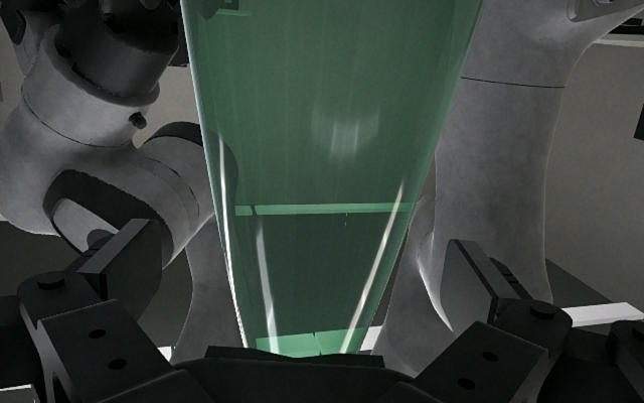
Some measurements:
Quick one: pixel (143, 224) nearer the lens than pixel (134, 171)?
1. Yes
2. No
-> 1
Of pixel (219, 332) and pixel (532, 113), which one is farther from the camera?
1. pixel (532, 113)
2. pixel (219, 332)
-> 2
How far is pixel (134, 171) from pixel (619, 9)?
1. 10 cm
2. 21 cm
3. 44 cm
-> 3
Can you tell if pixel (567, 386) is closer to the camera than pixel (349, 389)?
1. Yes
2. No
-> 2
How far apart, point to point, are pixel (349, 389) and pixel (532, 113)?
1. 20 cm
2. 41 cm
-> 2
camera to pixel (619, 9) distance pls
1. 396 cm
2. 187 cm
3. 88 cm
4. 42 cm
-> 4
